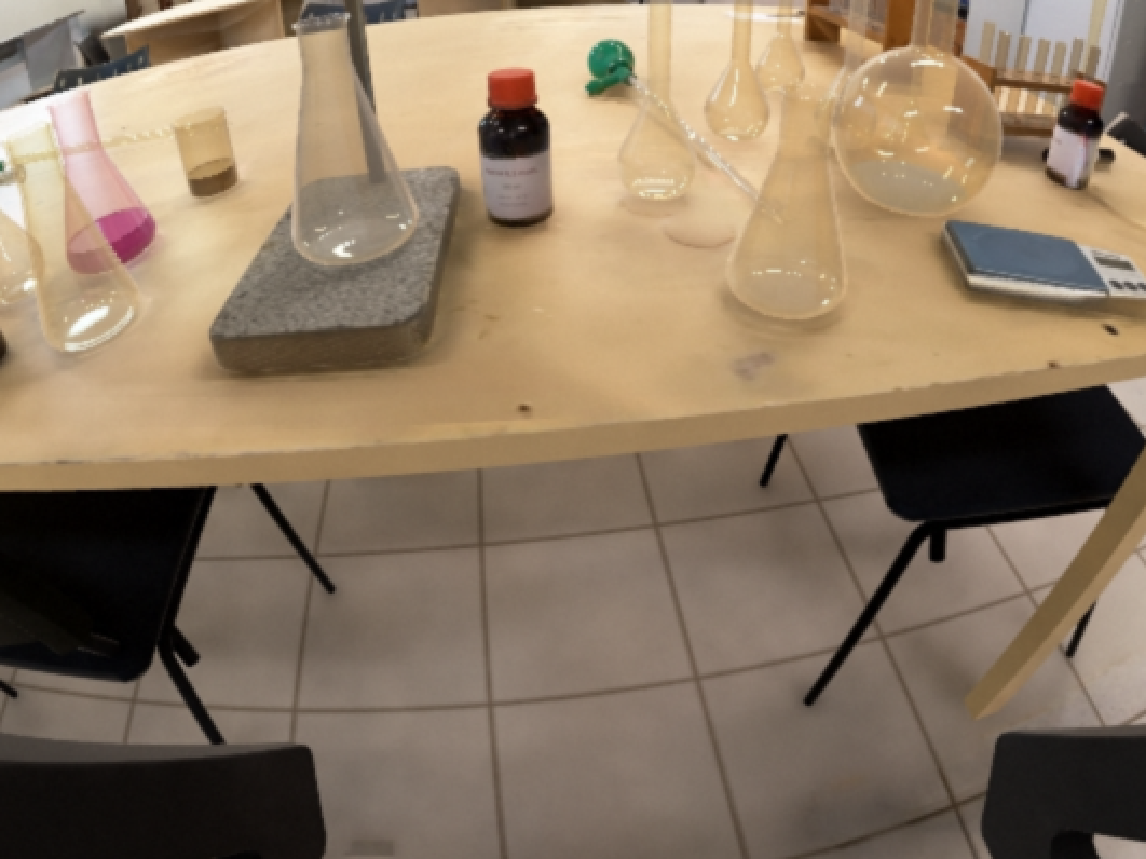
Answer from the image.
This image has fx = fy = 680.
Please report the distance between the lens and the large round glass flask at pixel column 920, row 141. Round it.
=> 40 cm.
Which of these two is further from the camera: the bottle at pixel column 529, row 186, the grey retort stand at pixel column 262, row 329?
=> The bottle.
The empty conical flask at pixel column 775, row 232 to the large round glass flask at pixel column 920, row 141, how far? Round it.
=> 16 cm.
